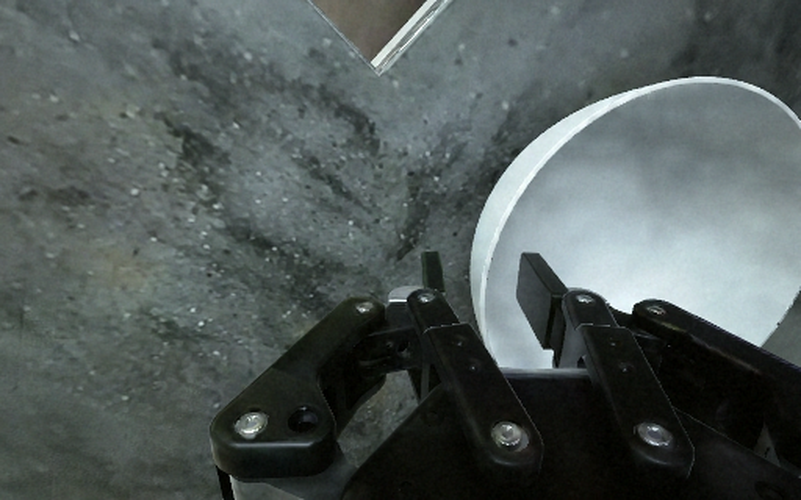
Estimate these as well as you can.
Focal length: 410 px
Question: How much more must the gripper move forward for its fingers to be level with pixel (593, 253)? Use centimetres. Tell me briefly.
Answer: Looks like 8.2 centimetres.

Question: how far pixel (686, 36) from gripper fingers
Use centimetres. Answer in a sentence.
Answer: Distance is 17.9 centimetres.

Question: Given the gripper's current pointing direction, how far ahead of the fingertips is pixel (107, 49)? Use centimetres. Tell me briefly.
Answer: 4.2 centimetres in the pointing direction.

Question: Determine the left-right offset of pixel (593, 253) from the fingertips. Use centimetres. Answer in a sentence.
Answer: It comes to 8.7 centimetres right.

